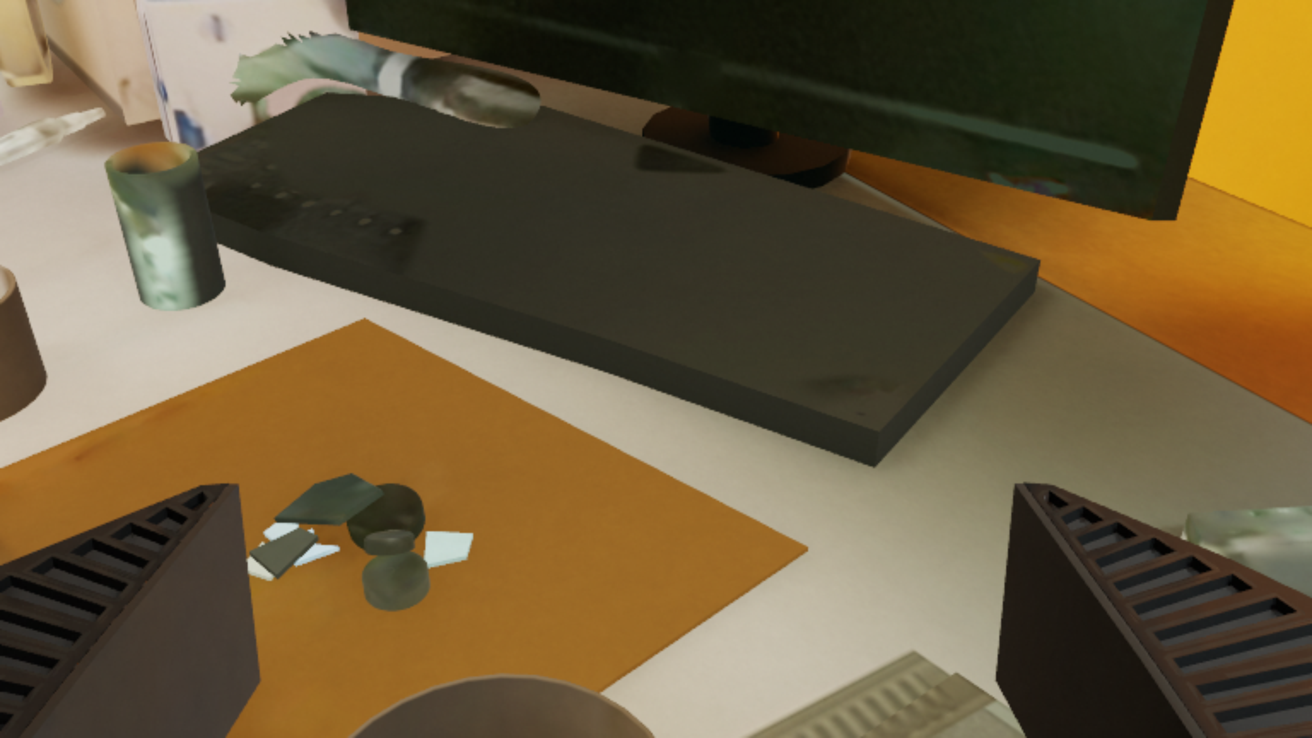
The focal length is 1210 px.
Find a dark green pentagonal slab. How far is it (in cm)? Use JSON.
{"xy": [306, 508], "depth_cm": 41.4}
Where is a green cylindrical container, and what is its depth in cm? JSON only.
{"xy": [161, 240], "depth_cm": 52.5}
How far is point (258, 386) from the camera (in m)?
0.490
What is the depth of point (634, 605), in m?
0.385
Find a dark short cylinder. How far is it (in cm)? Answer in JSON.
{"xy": [381, 590], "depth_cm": 37.9}
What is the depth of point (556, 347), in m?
0.510
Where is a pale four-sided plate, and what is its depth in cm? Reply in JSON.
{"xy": [456, 545], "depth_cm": 40.6}
